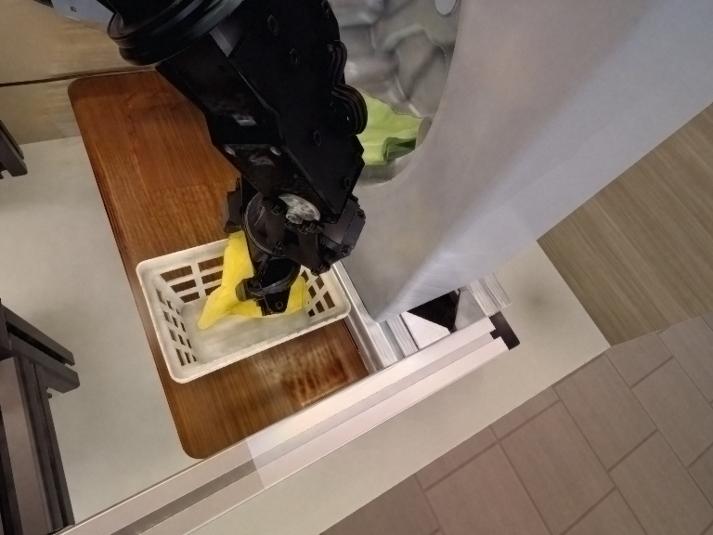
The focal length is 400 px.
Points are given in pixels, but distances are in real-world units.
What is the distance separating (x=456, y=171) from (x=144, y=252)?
0.31m

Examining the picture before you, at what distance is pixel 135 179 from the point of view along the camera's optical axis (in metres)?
0.41

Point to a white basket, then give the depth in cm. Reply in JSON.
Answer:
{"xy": [245, 337], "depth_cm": 36.5}

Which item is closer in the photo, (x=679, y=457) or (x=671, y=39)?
(x=671, y=39)

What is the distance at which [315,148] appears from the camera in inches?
5.37

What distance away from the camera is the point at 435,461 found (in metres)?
1.20

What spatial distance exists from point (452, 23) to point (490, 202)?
0.638ft

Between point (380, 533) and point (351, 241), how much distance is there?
1151mm

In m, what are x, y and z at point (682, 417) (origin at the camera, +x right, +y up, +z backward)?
(1.228, -0.564, -1.493)

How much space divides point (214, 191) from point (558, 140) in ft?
1.16

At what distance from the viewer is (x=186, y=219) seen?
0.41 metres

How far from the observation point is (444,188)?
21.9 cm

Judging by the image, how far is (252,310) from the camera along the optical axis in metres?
0.33

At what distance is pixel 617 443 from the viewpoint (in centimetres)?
137.8

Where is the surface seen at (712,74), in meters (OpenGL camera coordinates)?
(0.165, 0.089, -0.184)

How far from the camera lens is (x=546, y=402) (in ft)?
4.53

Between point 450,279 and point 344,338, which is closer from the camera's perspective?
point 450,279

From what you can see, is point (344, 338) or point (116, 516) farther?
point (344, 338)
